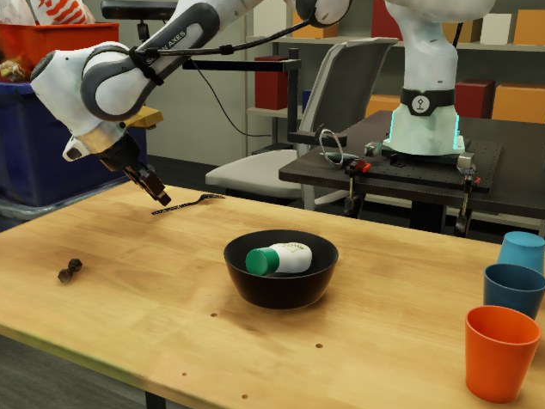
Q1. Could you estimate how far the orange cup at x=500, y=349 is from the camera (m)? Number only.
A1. 0.548

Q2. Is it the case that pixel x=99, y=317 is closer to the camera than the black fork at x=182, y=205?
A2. Yes.

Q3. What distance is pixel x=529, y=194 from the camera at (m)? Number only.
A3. 1.046

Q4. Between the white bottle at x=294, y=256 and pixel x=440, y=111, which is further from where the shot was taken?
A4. pixel x=440, y=111

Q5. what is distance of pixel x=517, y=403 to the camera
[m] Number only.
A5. 0.581

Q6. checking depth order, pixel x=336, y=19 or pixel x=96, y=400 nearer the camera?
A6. pixel x=336, y=19

